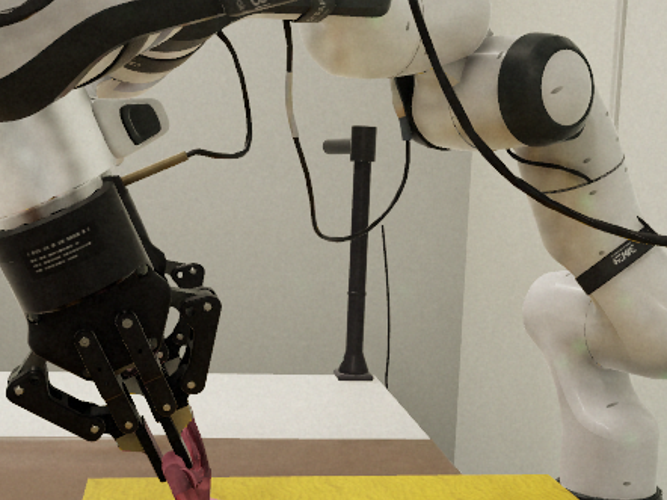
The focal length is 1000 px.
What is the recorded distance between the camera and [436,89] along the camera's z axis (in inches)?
38.36

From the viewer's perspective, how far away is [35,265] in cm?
51.8

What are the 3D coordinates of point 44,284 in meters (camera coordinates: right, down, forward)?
(-0.151, 0.018, 0.522)

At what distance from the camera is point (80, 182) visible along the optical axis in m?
0.513

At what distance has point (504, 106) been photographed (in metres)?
0.913

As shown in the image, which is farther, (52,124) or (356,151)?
(356,151)

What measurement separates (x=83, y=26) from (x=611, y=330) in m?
0.819

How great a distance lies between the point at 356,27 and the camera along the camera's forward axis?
806mm

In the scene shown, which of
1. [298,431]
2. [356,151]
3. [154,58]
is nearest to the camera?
[154,58]

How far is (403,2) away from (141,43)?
1.455 feet

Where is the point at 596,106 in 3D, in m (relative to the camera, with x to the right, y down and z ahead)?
(0.268, -0.146, 1.022)

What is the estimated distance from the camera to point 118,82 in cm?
74.3

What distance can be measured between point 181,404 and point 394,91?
20.89 inches

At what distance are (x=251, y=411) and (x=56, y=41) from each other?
4.190 ft

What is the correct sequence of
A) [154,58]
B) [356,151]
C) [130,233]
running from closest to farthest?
1. [130,233]
2. [154,58]
3. [356,151]

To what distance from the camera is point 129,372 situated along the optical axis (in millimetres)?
704

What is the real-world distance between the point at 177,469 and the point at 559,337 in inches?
26.54

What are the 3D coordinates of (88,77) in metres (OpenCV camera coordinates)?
(-0.104, -0.073, 0.428)

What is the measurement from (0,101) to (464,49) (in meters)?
0.604

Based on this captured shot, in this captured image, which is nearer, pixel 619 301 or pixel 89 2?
pixel 89 2

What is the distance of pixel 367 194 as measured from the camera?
6.116 ft

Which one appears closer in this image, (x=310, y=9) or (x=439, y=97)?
(x=310, y=9)

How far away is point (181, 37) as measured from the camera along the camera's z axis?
67.2 cm
